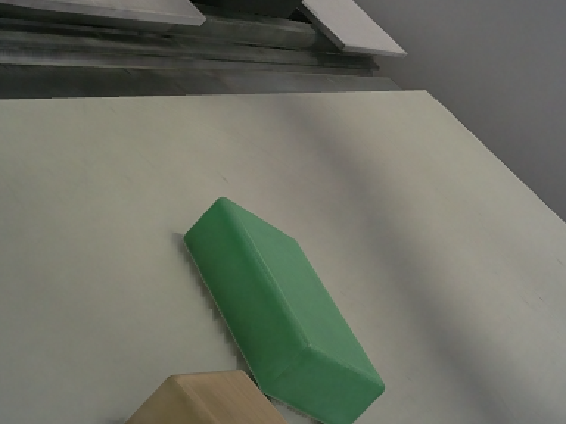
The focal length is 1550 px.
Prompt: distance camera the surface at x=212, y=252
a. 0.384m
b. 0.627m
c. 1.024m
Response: a

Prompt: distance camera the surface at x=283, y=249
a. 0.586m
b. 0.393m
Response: b

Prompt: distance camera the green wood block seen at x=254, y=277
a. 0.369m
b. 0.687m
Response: a

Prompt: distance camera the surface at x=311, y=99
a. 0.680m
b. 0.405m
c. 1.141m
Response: a

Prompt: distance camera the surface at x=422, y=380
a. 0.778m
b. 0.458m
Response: b

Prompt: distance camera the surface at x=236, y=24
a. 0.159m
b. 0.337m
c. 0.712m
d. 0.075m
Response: c

